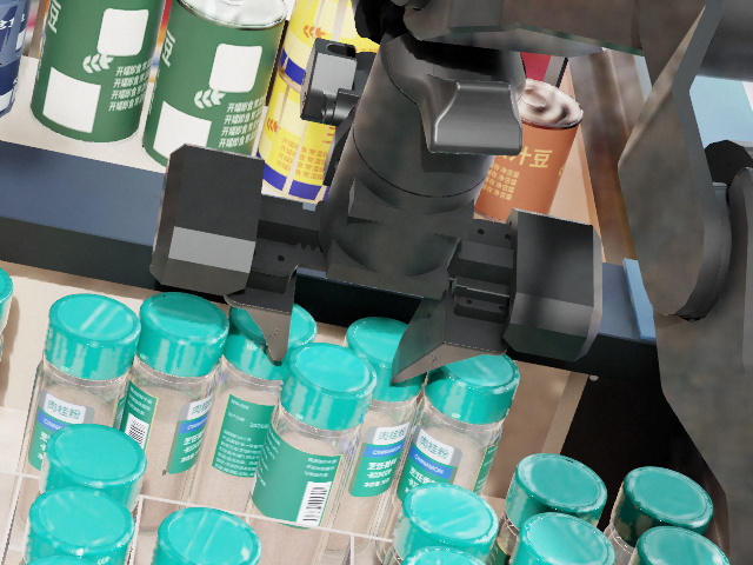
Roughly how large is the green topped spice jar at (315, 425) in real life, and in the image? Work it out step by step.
Actual size ≈ 8.4 cm
Opposite edges: (288, 521), (339, 345)
Size in pixels = sqrt((339 - 288)^2 + (521 - 345)^2) = 183 px
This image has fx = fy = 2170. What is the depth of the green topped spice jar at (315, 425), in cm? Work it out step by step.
Distance = focal length * actual size / size in pixels = 2170 * 8.4 / 183 = 99.6 cm
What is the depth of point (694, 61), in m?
0.563
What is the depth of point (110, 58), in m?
1.326
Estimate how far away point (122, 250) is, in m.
0.998
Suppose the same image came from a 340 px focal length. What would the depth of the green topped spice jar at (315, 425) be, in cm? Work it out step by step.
Distance = focal length * actual size / size in pixels = 340 * 8.4 / 183 = 15.6 cm
